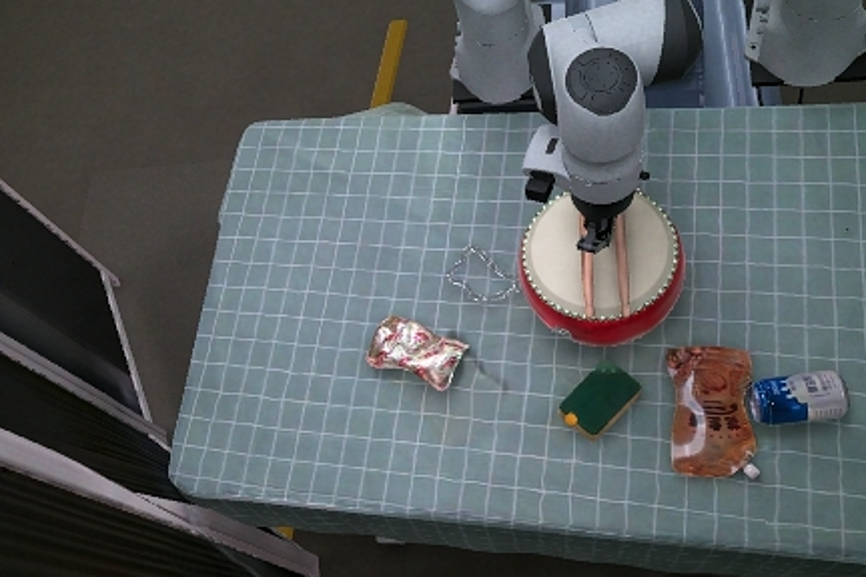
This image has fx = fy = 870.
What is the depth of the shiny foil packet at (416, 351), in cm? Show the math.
Actual size ≈ 14.7 cm
Endpoints: (373, 336), (456, 366)
Apparent size = √((456 − 373)² + (366 − 336)²) = 88 px
Distance = focal length × actual size / apparent size = 870 × 14.7 / 88 = 145.3 cm
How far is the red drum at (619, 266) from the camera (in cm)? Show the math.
Actual size ≈ 23.2 cm
Endpoints: (519, 270), (685, 265)
Apparent size = √((685 − 519)² + (270 − 265)²) = 166 px
Distance = focal length × actual size / apparent size = 870 × 23.2 / 166 = 121.6 cm
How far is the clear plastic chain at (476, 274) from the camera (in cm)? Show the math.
Actual size ≈ 10.0 cm
Endpoints: (458, 260), (505, 296)
Apparent size = √((505 − 458)² + (296 − 260)²) = 59 px
Distance = focal length × actual size / apparent size = 870 × 10.0 / 59 = 147.5 cm
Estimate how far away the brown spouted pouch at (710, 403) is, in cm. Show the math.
Actual size ≈ 18.7 cm
Endpoints: (707, 346), (714, 476)
Apparent size = √((714 − 707)² + (476 − 346)²) = 130 px
Distance = focal length × actual size / apparent size = 870 × 18.7 / 130 = 125.1 cm
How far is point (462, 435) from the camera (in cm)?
133.0
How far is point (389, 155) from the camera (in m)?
1.574
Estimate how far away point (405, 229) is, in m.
1.504
